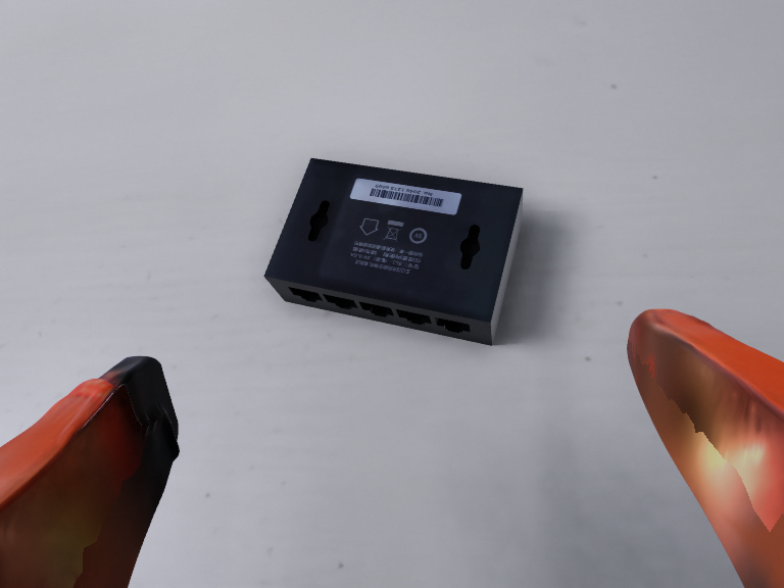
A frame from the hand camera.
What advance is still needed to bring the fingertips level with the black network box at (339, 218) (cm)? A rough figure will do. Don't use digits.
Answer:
ten centimetres
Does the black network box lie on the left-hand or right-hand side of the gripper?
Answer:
left
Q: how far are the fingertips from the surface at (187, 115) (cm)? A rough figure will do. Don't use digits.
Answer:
twenty-one centimetres
